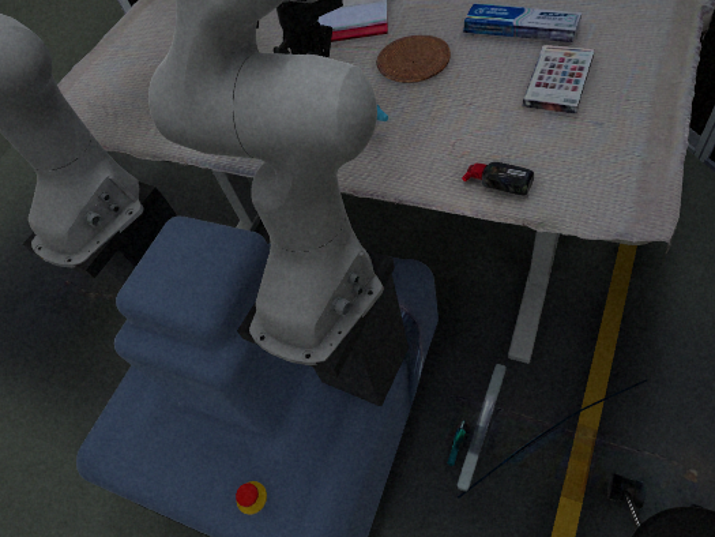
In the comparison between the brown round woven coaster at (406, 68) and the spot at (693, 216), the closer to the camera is the brown round woven coaster at (406, 68).
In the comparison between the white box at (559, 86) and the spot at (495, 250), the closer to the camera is the white box at (559, 86).
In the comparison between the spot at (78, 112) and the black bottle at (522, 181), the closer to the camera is the black bottle at (522, 181).
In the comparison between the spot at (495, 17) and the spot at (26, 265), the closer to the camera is the spot at (495, 17).
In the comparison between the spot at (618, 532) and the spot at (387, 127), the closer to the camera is the spot at (387, 127).
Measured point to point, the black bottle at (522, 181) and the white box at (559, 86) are 26 cm apart.
